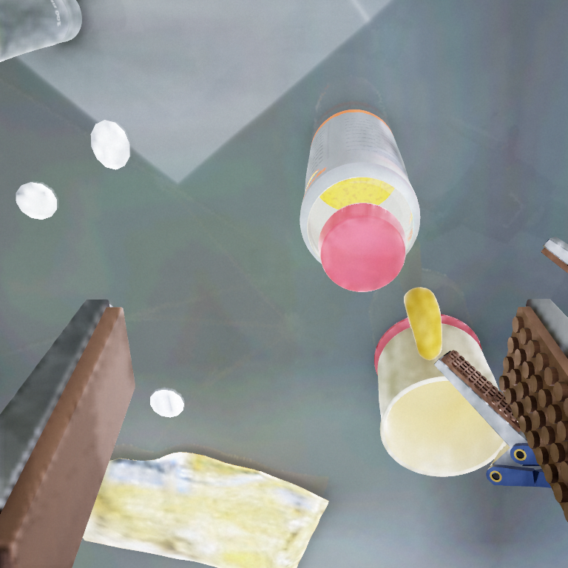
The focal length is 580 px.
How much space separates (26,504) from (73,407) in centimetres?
1.8

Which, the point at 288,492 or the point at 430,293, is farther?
the point at 288,492

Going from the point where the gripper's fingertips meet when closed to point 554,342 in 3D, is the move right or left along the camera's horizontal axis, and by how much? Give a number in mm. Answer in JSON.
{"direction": "right", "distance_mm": 41}

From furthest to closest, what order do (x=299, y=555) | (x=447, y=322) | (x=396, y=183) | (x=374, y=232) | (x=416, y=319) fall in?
(x=299, y=555), (x=447, y=322), (x=416, y=319), (x=396, y=183), (x=374, y=232)

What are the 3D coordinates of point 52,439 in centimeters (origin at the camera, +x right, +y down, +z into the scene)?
(-3.2, 2.2, 8.1)

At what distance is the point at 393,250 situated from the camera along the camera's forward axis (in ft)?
0.820

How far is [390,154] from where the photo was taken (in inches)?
12.16

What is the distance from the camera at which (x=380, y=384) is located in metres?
0.448

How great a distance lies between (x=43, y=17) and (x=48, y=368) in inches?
12.06

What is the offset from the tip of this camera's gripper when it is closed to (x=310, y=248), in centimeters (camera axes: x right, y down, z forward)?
(0.7, -2.4, 16.0)

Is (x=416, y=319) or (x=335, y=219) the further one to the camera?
(x=416, y=319)

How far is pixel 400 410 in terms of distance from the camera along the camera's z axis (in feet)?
1.584

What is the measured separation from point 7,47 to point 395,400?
0.320 meters

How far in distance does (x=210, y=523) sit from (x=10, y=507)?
1.839ft

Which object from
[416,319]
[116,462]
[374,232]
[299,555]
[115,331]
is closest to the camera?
[115,331]

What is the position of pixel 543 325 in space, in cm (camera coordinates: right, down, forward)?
(4.7, 0.8, 10.6)

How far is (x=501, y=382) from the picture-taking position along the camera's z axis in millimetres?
118

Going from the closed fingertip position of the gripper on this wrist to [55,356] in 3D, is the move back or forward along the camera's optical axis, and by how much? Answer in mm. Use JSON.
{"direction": "back", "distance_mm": 32}

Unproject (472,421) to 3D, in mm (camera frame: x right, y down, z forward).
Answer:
(150, 109, 461)

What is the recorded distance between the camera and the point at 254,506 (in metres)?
0.571

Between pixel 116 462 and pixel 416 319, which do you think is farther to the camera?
pixel 116 462

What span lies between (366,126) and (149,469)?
15.48 inches

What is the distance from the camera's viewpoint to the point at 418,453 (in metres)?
0.447

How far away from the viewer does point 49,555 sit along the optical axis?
3.04 inches

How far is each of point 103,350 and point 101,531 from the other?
583mm

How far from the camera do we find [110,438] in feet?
0.342

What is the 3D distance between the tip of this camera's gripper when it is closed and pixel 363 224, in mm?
124
